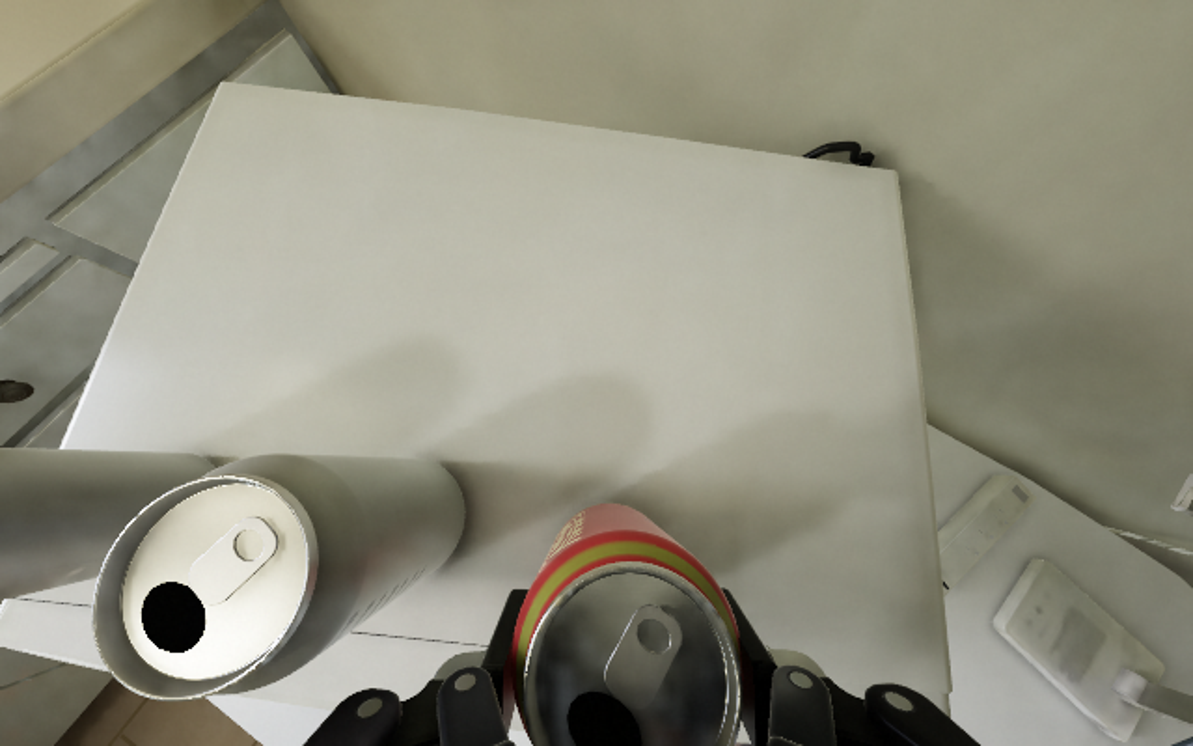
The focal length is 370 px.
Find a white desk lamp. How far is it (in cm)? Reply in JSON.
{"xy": [1098, 651], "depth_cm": 47.5}
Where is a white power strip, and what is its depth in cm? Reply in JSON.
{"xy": [979, 521], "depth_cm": 49.8}
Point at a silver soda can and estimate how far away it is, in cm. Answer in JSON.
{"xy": [327, 545], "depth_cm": 10.6}
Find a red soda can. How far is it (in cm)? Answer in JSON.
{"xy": [593, 629], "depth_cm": 9.7}
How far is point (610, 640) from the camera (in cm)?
9.6
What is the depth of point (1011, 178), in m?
0.27
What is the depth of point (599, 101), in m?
0.39
